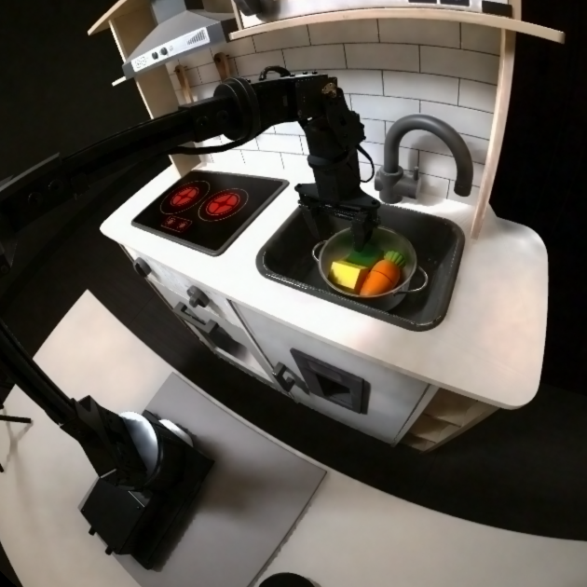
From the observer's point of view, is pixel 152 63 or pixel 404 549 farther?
pixel 152 63

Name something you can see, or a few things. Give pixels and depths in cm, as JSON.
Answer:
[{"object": "tap spout", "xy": [457, 150], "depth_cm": 25.4}, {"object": "faucet", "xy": [391, 185], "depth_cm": 36.9}]

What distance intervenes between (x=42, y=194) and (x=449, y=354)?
0.33 m

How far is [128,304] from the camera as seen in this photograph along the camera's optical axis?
120.2 cm

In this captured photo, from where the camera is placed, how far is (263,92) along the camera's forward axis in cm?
16.8

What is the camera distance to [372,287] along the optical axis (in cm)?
34.3

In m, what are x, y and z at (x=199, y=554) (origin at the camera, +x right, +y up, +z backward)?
(-0.122, -0.333, -0.259)

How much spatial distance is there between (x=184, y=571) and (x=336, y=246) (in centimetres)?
49.4

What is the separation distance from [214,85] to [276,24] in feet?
0.88

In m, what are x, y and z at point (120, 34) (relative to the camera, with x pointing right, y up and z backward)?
(-0.329, 0.462, -0.324)

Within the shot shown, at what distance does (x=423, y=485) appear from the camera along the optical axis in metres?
0.59

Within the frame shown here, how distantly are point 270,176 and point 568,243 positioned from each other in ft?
4.04

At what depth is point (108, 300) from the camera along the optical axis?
1.25m

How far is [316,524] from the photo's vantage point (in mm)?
275

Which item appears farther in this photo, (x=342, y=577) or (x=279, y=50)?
(x=279, y=50)

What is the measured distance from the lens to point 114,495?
0.899ft

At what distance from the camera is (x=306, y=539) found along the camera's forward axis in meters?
0.27

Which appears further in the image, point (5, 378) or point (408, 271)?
point (5, 378)
